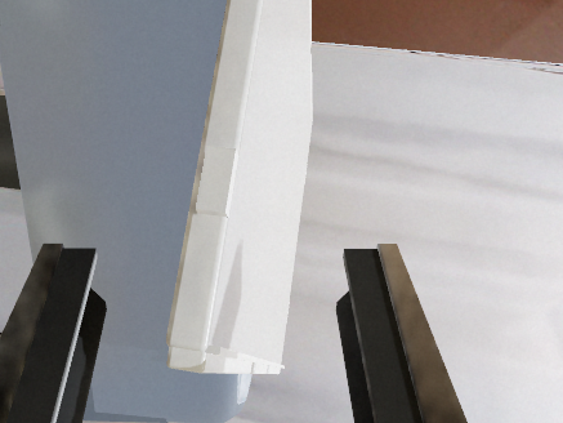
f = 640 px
**I want to know how far the point at [255, 248] is from the camera.
[1] 29 cm
[2] 66 cm
[3] 44 cm
[4] 19 cm**
4

**What's the camera depth reading for the white panel located at [226, 304]?
[1] 3 cm
[2] 7 cm
[3] 1 cm
[4] 15 cm**
4

**From where the camera sits, does the point at [93, 118] lie nearer than the point at [59, 295]?
[1] No
[2] Yes**
1

**Tell me whether the point at [178, 128] is closer to the camera than the point at [275, 206].
[1] Yes
[2] No**
1

**How far away from the viewer does the point at [175, 244] sit?
[1] 23 cm
[2] 35 cm**
1

**Estimate the distance from the camera to the point at [138, 172].
[1] 46 cm
[2] 100 cm
[3] 21 cm**
3

